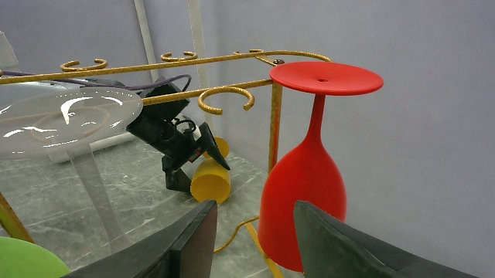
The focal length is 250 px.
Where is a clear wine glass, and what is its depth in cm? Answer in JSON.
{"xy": [53, 127], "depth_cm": 10.2}
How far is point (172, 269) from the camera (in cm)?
5.5
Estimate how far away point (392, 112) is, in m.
0.346
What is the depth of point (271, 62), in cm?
22.7
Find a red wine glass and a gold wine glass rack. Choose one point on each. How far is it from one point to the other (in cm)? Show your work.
Red wine glass: at (288, 183), depth: about 19.9 cm
Gold wine glass rack: at (72, 71), depth: about 19.3 cm
Difference in the image plane: about 19.0 cm
Depth difference = 19.9 - 19.3 = 0.6 cm
Total distance = sqrt(difference in the image plane^2 + depth difference^2) = sqrt(19.0^2 + 0.6^2) = 19.0 cm
